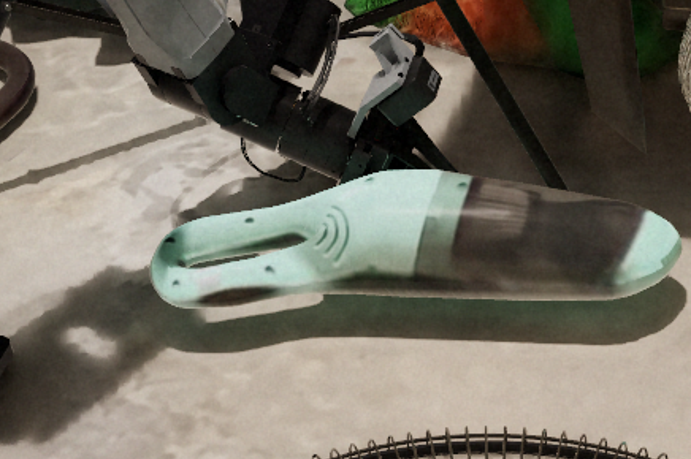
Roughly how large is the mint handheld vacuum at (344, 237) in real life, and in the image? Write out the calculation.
Real span ≈ 36.4 cm
Endpoints: (160, 241), (676, 231)
Span in pixels = √((676 - 160)² + (241 - 231)²) = 516 px
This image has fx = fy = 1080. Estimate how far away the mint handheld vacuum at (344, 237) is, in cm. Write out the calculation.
Depth = focal length × real span / span in pixels = 1080 × 36.4 / 516 = 76.2 cm
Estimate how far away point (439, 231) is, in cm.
72.2
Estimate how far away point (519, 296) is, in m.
0.746
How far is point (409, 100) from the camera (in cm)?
79.9
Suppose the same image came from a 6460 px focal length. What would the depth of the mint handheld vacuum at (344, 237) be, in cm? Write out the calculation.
Depth = focal length × real span / span in pixels = 6460 × 36.4 / 516 = 455.7 cm
